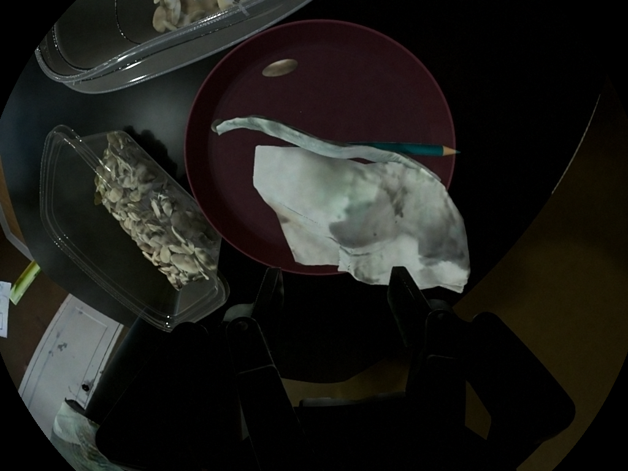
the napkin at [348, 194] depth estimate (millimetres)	130
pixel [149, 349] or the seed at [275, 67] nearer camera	seed at [275, 67]
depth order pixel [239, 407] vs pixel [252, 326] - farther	pixel [239, 407]
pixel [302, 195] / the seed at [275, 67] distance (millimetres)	85
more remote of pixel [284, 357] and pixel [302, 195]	pixel [284, 357]
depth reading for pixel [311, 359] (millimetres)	352
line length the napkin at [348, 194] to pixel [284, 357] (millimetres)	326
